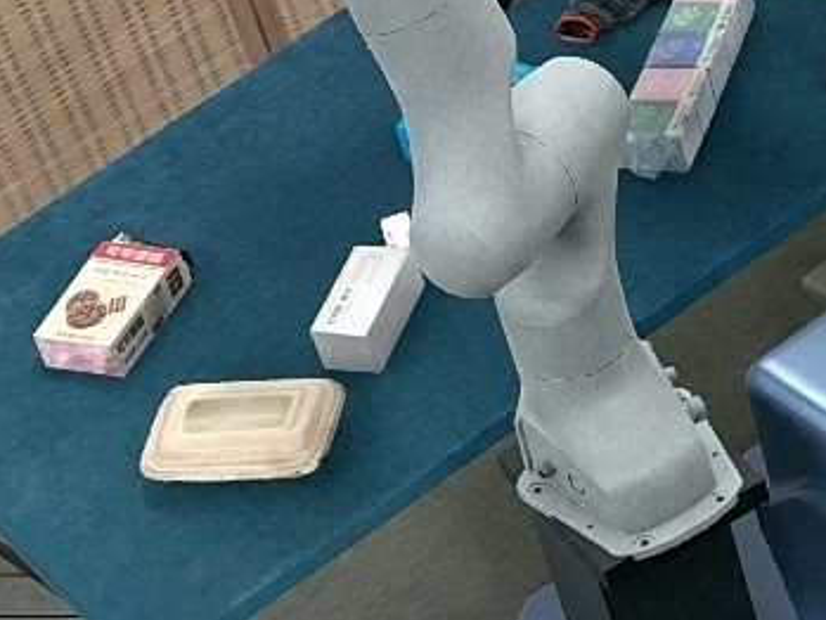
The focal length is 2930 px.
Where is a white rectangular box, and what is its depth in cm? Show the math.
Pixel: (377, 320)
Edges: (337, 368), (397, 248)
Apparent size = sqrt((397 - 337)^2 + (368 - 248)^2) = 134 px
Real size ≈ 14.1 cm
Depth = focal length * real size / apparent size = 2930 * 14.1 / 134 = 308.3 cm
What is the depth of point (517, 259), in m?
2.459
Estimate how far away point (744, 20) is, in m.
3.141
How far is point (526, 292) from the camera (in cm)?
257.2
